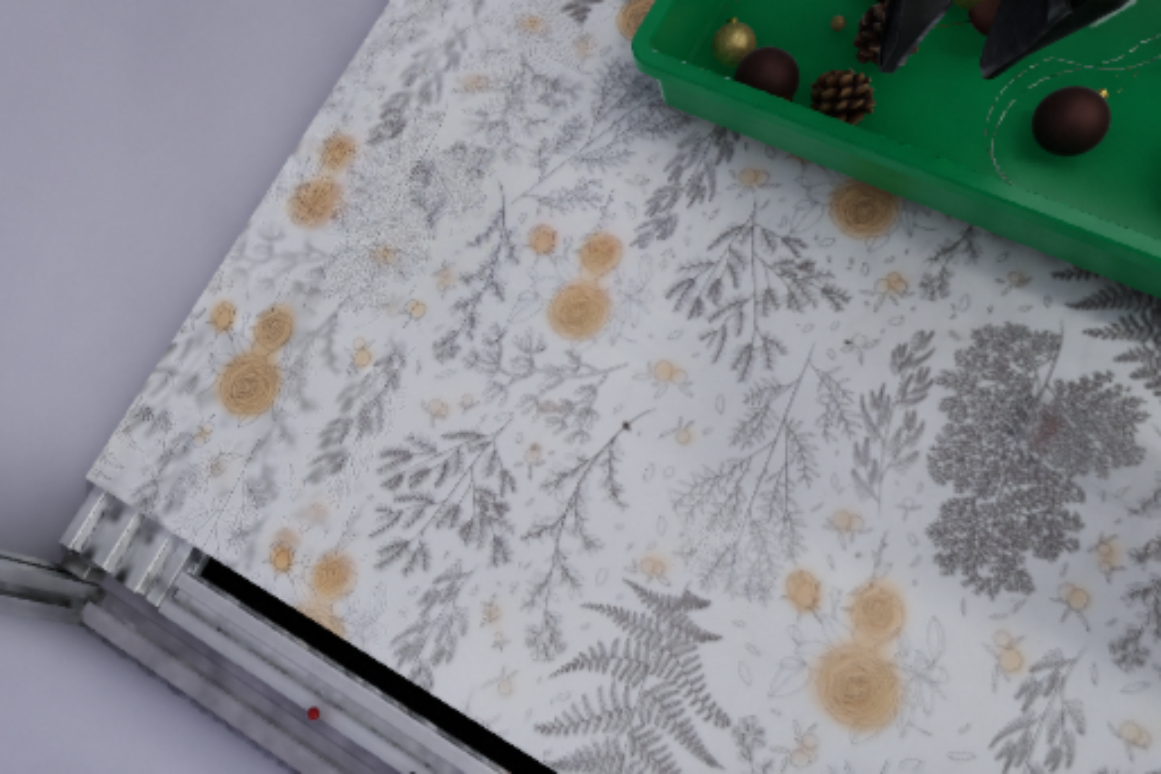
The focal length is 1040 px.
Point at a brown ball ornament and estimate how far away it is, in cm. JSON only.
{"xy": [1073, 127], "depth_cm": 58.6}
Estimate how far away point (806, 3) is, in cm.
68.7
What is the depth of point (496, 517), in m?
0.624
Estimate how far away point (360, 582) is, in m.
0.629
